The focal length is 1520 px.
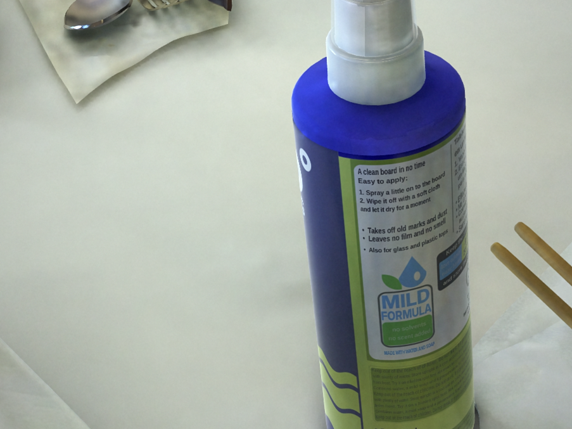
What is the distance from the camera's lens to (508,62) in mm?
692

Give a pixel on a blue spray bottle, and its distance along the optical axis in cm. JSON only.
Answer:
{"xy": [376, 248], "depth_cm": 44.0}

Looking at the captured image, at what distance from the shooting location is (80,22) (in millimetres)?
748

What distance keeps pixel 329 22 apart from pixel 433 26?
51 millimetres

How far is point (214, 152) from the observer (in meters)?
0.658

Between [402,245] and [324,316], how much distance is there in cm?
4.5

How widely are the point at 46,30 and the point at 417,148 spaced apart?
36.9cm

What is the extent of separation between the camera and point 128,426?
533mm

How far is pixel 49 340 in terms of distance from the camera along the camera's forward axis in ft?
1.877

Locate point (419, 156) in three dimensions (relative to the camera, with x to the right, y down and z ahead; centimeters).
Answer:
(3.7, -1.6, 42.2)

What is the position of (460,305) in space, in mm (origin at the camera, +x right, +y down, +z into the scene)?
(54, 28, 468)

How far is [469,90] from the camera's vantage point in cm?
67.7

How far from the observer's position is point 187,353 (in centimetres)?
55.9

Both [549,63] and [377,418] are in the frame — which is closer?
[377,418]

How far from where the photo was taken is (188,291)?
1.926 ft

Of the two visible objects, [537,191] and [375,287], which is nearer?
[375,287]

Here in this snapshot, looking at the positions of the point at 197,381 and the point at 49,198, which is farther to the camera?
the point at 49,198

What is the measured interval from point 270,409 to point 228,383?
0.067ft
